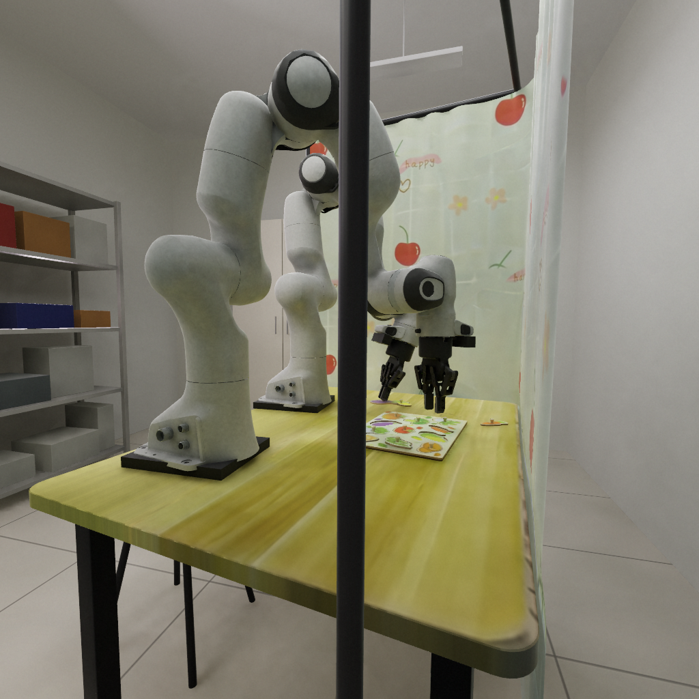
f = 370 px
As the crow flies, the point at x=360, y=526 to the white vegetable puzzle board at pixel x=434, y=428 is 660 mm.
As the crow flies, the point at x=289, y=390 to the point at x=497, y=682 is 1004 mm.
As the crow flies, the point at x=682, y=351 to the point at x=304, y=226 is 1609 mm.
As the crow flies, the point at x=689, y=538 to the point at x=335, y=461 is 1636 mm.
